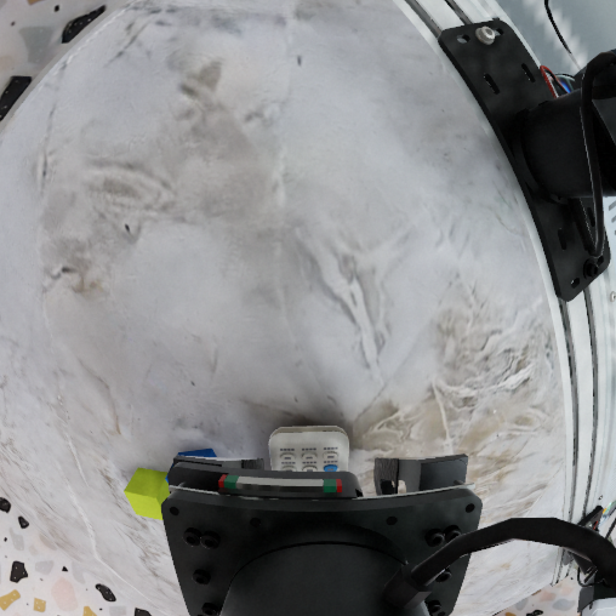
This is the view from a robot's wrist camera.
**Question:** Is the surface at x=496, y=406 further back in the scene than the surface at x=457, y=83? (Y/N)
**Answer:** Y

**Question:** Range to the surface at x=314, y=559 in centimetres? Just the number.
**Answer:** 5.6

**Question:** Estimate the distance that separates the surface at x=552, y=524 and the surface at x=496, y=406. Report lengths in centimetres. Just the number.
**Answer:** 18.8

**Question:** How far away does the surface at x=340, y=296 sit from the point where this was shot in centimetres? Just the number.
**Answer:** 16.6

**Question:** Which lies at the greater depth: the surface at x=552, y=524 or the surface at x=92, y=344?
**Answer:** surface at x=92, y=344

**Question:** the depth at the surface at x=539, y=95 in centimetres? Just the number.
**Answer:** 12.8

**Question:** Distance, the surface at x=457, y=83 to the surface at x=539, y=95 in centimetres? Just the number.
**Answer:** 6.4

